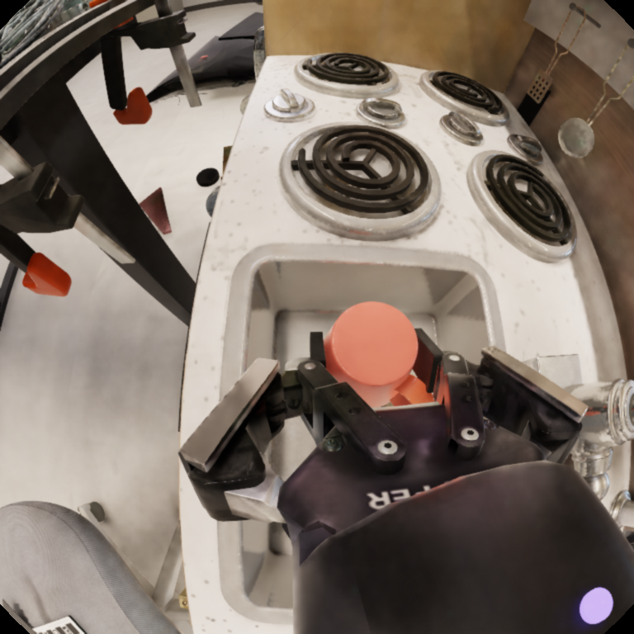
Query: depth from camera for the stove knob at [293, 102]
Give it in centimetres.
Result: It's roughly 23.0 centimetres from the lens.
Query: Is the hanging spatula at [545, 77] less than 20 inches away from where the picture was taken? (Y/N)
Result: Y
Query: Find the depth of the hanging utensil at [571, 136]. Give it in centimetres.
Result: Estimated at 17.4 centimetres.
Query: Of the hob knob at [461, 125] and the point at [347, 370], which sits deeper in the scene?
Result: That would be the hob knob at [461, 125].
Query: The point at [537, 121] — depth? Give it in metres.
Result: The depth is 0.269 metres.
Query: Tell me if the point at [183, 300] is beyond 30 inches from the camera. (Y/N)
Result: N
